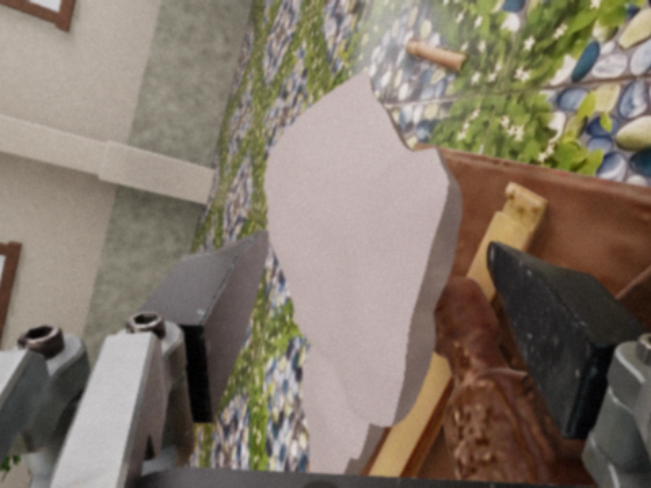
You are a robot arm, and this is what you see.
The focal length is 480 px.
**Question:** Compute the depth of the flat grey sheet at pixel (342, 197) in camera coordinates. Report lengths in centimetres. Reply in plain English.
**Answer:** About 15.9 centimeters.

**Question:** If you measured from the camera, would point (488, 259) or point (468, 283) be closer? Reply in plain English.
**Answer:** It looks like point (488, 259) is nearer.

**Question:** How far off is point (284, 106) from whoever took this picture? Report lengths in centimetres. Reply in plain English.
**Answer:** Maybe 192.0 centimeters.

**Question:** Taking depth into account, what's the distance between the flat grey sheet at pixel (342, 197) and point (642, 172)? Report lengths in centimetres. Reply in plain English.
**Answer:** Estimated: 52.9 centimeters.

